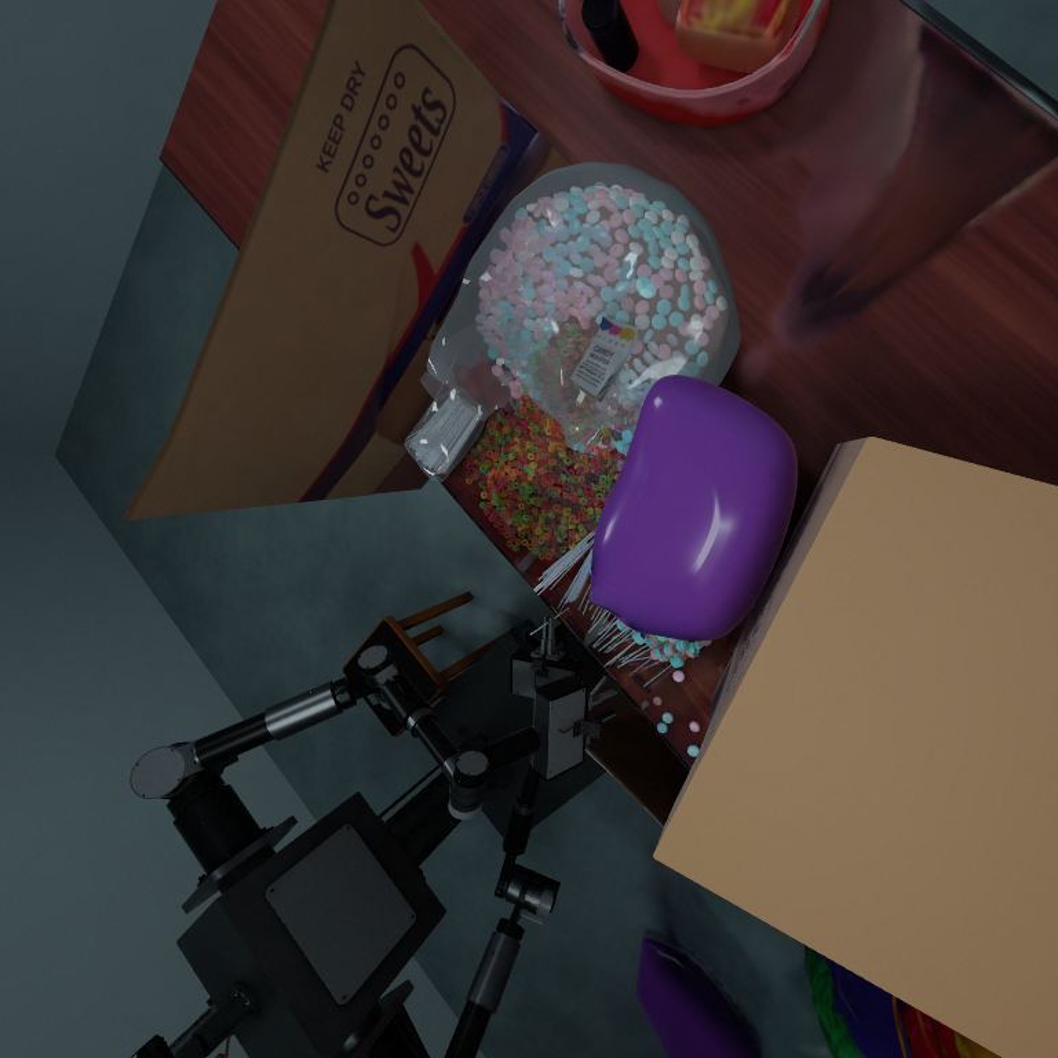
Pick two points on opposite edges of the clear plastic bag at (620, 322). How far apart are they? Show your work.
Physical size ≈ 49.4 cm
Opposite edges: (473, 255), (727, 371)
Apparent size = √((727 - 473)² + (371 - 255)²) = 279 px
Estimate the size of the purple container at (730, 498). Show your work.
Physical size ≈ 34.9 cm
Opposite edges: (651, 634), (741, 398)
Apparent size = √((741 - 651)² + (634 - 398)²) = 253 px
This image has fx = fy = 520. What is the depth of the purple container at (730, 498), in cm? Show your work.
Depth = focal length · physical size / apparent size = 520 · 34.9 / 253 = 71.7 cm
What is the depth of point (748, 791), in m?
0.529
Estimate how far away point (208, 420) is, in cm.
81.0
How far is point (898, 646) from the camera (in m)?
0.459
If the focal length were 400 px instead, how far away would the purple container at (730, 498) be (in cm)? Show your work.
Depth = focal length · physical size / apparent size = 400 · 34.9 / 253 = 55.2 cm
